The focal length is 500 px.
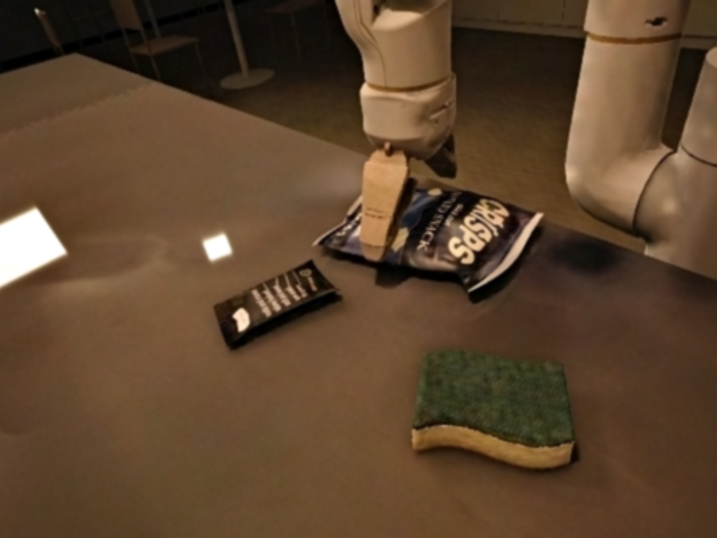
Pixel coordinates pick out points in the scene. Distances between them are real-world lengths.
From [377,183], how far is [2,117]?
1169 millimetres

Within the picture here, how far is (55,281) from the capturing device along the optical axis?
0.60 meters

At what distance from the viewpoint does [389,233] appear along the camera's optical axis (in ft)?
1.57

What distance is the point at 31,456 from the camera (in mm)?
403

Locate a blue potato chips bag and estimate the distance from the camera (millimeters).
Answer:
[425, 232], 525 millimeters

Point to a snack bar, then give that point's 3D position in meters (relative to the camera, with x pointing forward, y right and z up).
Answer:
(299, 285), at (0.510, -0.060, -0.017)

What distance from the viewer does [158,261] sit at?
23.89 inches

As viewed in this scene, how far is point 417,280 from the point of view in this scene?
0.52m

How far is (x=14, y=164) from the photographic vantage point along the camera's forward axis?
932mm

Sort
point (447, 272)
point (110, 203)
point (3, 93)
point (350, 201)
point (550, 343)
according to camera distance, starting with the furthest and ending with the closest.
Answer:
point (3, 93), point (110, 203), point (350, 201), point (447, 272), point (550, 343)

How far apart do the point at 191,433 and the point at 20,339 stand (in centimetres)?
25.9

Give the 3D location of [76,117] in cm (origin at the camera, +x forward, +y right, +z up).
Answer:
(111.6, -63.4, 34.0)

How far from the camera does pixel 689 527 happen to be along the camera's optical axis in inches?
11.88

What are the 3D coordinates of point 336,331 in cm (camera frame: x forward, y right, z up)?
(47.2, -2.0, -5.9)

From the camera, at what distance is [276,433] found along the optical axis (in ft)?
1.28

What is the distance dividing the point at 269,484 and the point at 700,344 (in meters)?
0.36

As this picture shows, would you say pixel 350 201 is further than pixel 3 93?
No

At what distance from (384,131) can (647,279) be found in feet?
0.94

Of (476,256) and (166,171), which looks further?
(166,171)
